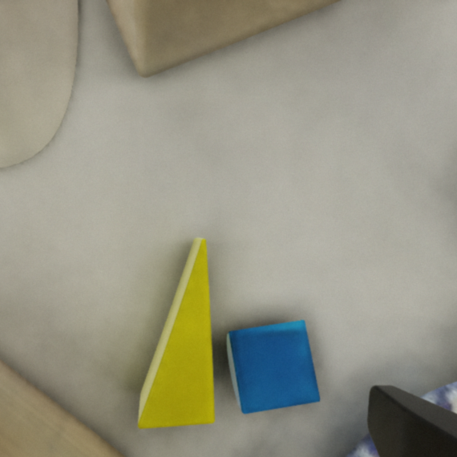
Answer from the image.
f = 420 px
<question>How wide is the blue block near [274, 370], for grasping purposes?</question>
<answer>approx. 1.2 in</answer>
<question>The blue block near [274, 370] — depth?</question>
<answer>approx. 5.9 in</answer>
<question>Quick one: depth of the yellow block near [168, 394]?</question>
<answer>approx. 5.3 in</answer>
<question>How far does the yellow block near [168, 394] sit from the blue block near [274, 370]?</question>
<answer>approx. 1.6 in</answer>
